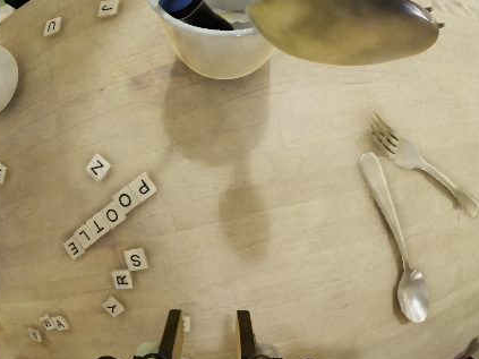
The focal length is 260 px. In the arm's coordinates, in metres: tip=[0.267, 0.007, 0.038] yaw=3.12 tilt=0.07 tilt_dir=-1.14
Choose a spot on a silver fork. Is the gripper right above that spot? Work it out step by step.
Silver fork: at (404, 156)
Spot straight below the gripper: (215, 265)
Error right in the image ≈ 0.179 m
Error up in the image ≈ 0.103 m
Image right, in the arm's axes = (cos(yaw), sin(yaw)) = (cos(3.12), sin(3.12)) = (-1.000, 0.022)
Image up, in the arm's axes = (-sin(yaw), cos(yaw)) = (-0.022, -1.000)
Move = error right × image right + error up × image up = 0.179 × (-1.000, 0.022) + 0.103 × (-0.022, -1.000) = (-0.181, -0.099) m
Target = tip + move = (0.267, 0.007) + (-0.181, -0.099) = (0.086, -0.092) m
Distance to move = √((-0.181)² + (-0.099)²) = 0.206 m
Lined up (within 0.02 m)? 0.206 ≥ 0.02, so no
